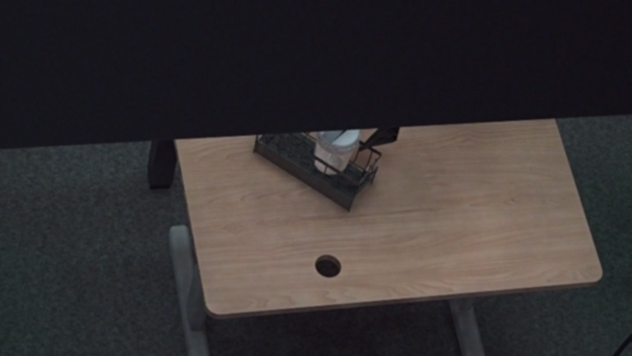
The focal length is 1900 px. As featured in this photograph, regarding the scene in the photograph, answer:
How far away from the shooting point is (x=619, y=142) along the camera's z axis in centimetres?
470.7

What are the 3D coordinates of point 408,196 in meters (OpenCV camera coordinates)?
(0.184, 0.037, 3.767)

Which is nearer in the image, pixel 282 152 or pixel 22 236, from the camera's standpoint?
pixel 282 152

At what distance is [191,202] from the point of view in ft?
12.052

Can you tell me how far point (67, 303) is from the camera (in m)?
4.195

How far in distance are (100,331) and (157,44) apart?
2415 millimetres

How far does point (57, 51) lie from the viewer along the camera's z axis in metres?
1.798

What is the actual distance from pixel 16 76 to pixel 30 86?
0.64 inches

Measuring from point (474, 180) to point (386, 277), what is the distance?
0.308 meters

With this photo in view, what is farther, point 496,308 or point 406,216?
point 496,308

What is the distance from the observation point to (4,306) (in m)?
4.166

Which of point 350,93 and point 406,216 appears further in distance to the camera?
point 406,216

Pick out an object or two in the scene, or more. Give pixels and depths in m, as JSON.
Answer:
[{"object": "dark green wire basket", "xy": [295, 153], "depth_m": 3.737}]

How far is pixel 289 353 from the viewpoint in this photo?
13.845 ft

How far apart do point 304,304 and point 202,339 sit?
2.025 feet

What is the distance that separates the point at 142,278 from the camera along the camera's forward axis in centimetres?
426.4

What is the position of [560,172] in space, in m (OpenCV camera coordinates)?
(0.498, -0.011, 3.863)

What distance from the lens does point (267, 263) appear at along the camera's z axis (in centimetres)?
362.6
